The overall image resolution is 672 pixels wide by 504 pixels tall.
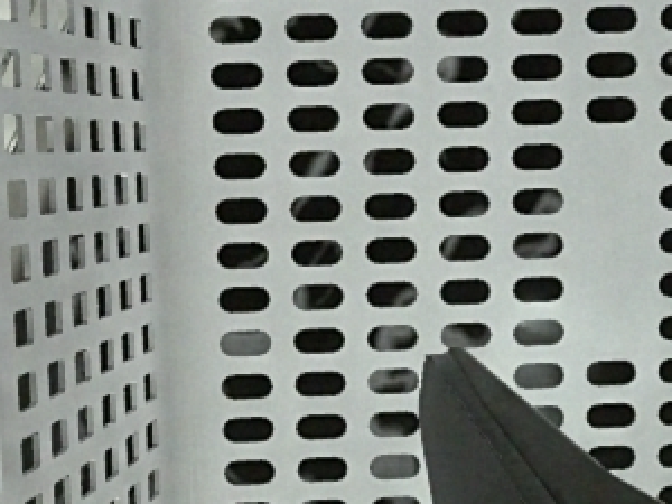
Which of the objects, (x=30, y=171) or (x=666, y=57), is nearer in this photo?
(x=30, y=171)

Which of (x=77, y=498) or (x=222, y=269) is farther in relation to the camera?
(x=222, y=269)

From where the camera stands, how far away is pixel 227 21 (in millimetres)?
329

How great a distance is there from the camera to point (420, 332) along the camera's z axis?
33.2 cm

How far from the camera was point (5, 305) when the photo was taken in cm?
23.4

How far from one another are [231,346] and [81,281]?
0.071 m

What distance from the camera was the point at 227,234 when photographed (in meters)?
0.325

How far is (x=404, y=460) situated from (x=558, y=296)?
5.0 cm

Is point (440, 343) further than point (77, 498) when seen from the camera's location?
Yes

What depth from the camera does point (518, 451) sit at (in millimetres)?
113

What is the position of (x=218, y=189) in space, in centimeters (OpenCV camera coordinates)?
(-2.5, -1.3, 32.4)

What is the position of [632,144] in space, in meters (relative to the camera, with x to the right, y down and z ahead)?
(0.063, -0.023, 0.333)

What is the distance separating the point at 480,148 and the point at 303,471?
0.266 ft

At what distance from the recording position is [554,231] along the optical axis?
1.093 ft

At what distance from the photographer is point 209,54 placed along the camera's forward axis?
1.055 ft

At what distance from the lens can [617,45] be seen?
331 mm
